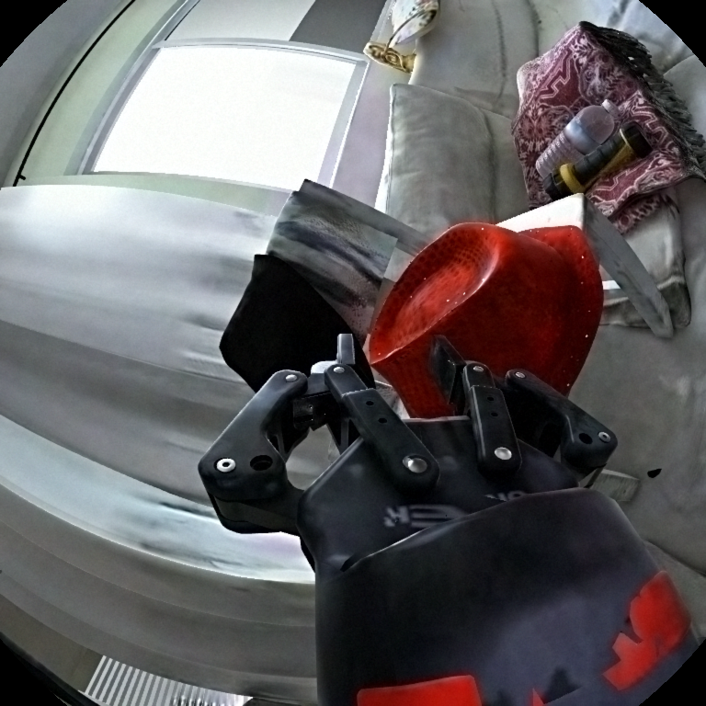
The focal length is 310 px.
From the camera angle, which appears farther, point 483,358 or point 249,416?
point 483,358

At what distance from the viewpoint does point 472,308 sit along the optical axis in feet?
0.62

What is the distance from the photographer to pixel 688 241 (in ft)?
0.67

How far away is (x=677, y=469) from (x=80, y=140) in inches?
70.41

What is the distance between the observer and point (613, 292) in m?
0.28

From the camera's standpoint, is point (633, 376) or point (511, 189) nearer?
point (633, 376)

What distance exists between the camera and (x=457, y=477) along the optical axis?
0.07 m

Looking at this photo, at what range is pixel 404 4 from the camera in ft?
1.81

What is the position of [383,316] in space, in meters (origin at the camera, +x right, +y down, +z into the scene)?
(0.029, -0.034, 0.292)

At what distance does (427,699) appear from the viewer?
0.02 metres

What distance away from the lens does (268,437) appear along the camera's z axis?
3.60 inches

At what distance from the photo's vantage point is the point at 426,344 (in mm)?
214

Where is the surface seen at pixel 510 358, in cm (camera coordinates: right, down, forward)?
(10.8, 0.4, 19.5)

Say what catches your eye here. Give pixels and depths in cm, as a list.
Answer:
- red patterned cloth (565, 80): 28.6 cm
- white chair (552, 215): 23.3 cm

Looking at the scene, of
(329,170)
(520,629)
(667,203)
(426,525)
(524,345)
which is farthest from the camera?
(329,170)

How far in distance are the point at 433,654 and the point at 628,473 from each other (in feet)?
1.55

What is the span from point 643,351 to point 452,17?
1.11m

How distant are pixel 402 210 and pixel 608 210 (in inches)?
15.06
